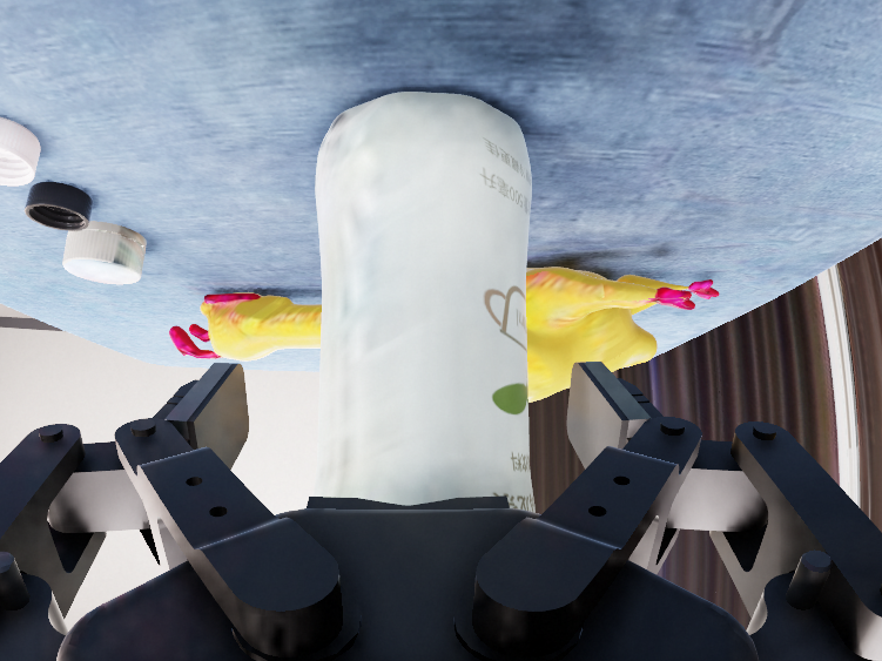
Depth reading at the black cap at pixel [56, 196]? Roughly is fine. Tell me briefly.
Close to 0.20 m.
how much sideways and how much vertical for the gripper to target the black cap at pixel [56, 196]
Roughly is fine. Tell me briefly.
It needs 0.14 m left and 0.05 m up.
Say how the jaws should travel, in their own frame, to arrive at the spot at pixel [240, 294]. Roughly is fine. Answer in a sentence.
It's 0.10 m left, 0.02 m down and 0.19 m forward in the gripper's frame.
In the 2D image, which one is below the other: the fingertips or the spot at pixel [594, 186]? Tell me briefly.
The fingertips appear below the spot at pixel [594, 186] in the 2D image.
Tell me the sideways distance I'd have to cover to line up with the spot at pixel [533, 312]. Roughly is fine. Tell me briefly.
Close to 0.06 m right.
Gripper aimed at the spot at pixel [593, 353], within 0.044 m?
no
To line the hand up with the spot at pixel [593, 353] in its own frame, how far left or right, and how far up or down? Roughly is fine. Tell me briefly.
The gripper should go 0.09 m right and 0.04 m down.
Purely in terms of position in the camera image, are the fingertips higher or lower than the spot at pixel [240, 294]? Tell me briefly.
In the camera image, the fingertips appear lower than the spot at pixel [240, 294].
